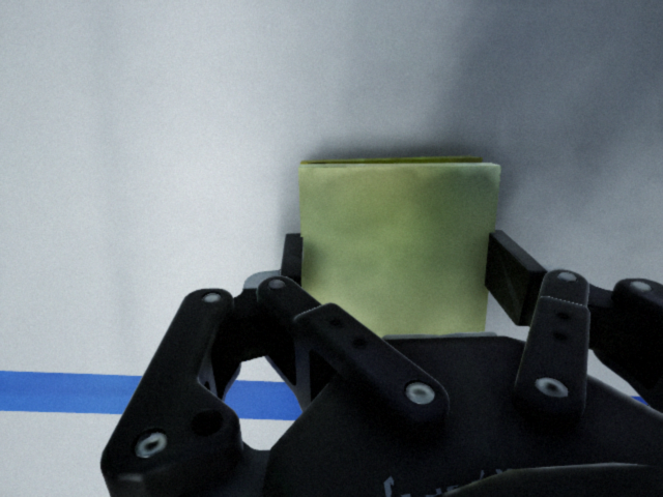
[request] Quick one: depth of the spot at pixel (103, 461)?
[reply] Looking through the camera, the spot at pixel (103, 461) is about 7.0 cm away.
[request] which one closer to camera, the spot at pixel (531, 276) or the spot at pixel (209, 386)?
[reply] Of the two, the spot at pixel (531, 276) and the spot at pixel (209, 386), the one nearest the camera is the spot at pixel (209, 386).
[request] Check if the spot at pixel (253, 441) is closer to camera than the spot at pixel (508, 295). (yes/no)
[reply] no
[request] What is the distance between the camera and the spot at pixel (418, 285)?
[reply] The depth of the spot at pixel (418, 285) is 16.5 cm.
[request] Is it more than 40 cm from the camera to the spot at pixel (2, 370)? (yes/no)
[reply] no
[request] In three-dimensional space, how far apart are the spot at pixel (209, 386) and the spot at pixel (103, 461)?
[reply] The distance from the spot at pixel (209, 386) to the spot at pixel (103, 461) is 3.1 cm.
